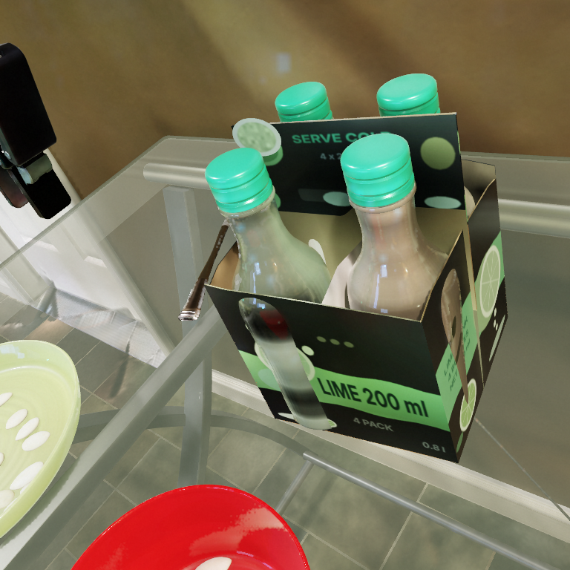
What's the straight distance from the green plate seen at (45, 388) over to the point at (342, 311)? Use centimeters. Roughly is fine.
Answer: 28 cm.
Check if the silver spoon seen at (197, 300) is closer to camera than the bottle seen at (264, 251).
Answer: No.
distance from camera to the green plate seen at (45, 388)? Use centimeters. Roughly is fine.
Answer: 40 cm.
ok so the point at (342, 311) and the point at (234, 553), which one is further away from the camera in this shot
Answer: The point at (234, 553).
